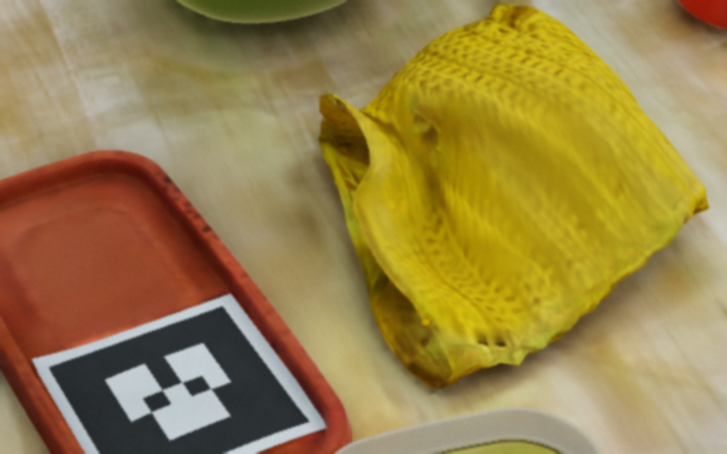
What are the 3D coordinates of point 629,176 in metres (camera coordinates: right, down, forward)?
(0.122, -0.023, 0.794)

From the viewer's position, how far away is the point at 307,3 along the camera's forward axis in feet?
3.03

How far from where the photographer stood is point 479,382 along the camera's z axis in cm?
76.4

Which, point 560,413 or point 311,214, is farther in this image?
point 311,214

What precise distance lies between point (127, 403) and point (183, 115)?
0.21 m

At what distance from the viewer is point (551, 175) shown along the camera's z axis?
0.80 m

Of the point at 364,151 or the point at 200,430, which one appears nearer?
the point at 200,430

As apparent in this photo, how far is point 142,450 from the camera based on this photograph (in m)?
0.73

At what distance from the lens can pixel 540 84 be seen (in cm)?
81.4

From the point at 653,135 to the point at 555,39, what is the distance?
7.9cm

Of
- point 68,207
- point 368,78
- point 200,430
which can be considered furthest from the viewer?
point 368,78

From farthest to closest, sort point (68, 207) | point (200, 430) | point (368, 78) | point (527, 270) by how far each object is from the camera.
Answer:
1. point (368, 78)
2. point (68, 207)
3. point (527, 270)
4. point (200, 430)

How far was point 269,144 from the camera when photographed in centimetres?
89.0

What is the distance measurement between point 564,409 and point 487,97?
0.15 metres

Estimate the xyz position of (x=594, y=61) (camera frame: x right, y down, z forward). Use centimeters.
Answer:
(11.1, -8.0, 83.7)

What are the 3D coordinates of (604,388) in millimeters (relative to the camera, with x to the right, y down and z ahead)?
(106, 71, 762)

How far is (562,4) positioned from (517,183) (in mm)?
219

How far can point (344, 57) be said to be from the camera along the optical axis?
948mm

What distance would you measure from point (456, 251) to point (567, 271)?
54 millimetres

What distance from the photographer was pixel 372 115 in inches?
32.98

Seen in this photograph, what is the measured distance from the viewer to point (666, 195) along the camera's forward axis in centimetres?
79.3

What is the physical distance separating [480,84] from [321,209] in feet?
0.33

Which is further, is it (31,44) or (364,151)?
(31,44)
